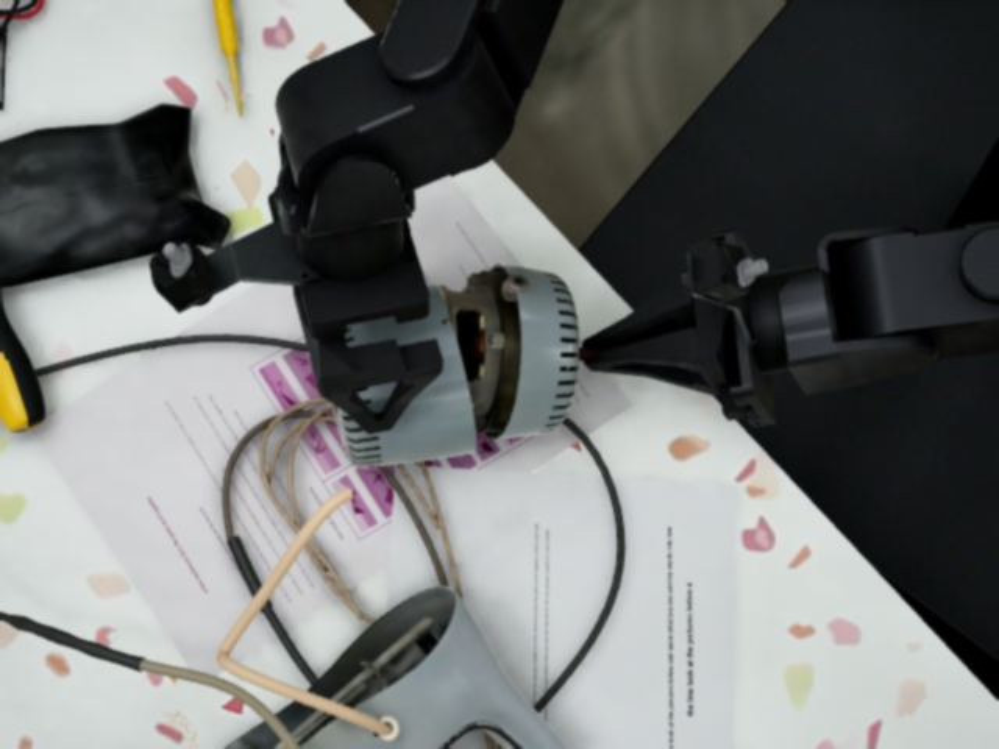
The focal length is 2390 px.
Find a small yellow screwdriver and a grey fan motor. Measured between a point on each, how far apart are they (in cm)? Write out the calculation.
Small yellow screwdriver: pixel (231, 38), depth ≈ 148.6 cm
Grey fan motor: pixel (511, 367), depth ≈ 133.4 cm
Offset across the image ≈ 26.9 cm
Depth offset = 148.6 − 133.4 = 15.2 cm
Total distance = √(offset across the image² + depth offset²) = √(26.9² + 15.2²) = 30.9 cm
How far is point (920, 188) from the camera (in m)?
2.028
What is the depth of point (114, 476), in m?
1.397
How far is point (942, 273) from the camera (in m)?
1.318
